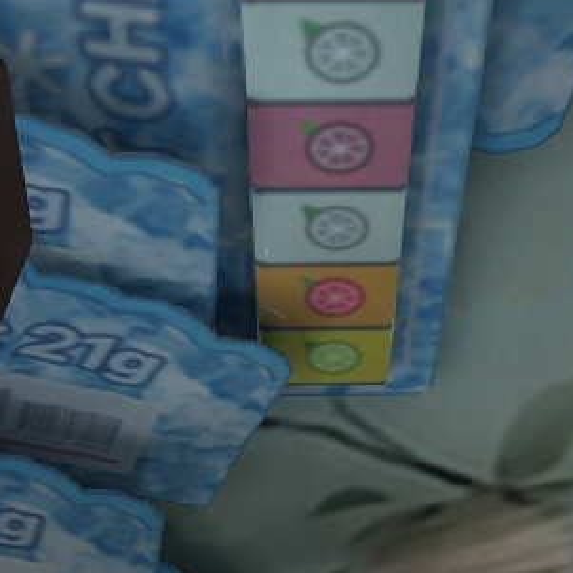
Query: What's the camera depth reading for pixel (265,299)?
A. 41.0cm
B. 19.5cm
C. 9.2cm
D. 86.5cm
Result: B
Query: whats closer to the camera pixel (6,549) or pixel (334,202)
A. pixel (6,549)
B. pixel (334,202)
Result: B
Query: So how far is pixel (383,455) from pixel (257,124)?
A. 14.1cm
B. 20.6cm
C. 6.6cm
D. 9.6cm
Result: D
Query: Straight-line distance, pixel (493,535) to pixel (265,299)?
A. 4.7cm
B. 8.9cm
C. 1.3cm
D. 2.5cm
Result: B
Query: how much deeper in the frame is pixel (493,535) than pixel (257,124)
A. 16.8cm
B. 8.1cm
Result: B
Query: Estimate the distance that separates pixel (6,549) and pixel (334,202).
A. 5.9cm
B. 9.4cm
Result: B
